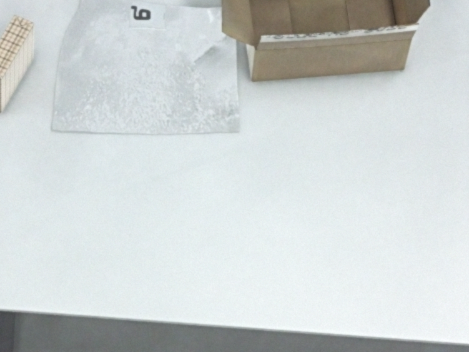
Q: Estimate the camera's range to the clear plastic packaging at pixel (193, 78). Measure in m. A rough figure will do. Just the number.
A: 3.5
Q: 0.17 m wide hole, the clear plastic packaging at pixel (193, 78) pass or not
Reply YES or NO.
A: NO
